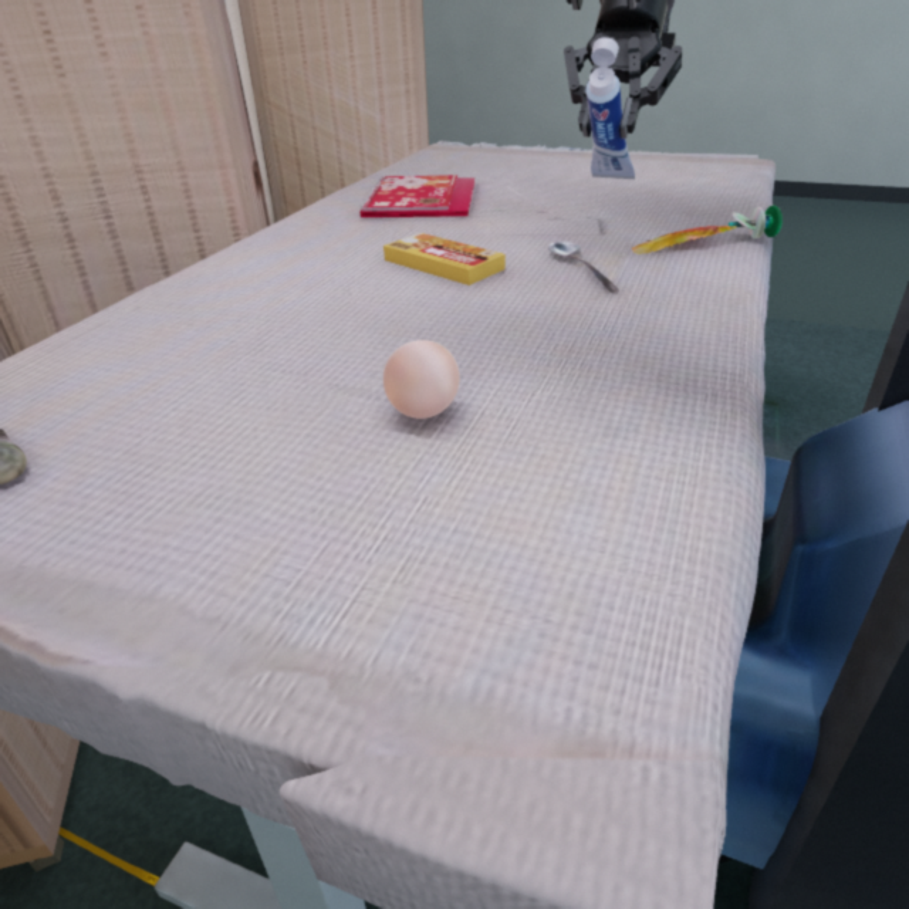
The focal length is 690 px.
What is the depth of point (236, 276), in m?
0.878
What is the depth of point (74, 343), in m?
0.727
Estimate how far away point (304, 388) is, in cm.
62.8
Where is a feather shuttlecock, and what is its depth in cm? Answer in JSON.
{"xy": [757, 223], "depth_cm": 91.3}
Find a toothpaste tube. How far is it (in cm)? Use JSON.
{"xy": [605, 97], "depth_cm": 71.9}
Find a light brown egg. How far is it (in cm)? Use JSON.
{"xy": [406, 372], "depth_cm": 53.4}
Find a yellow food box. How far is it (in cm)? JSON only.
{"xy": [467, 267], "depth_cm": 81.6}
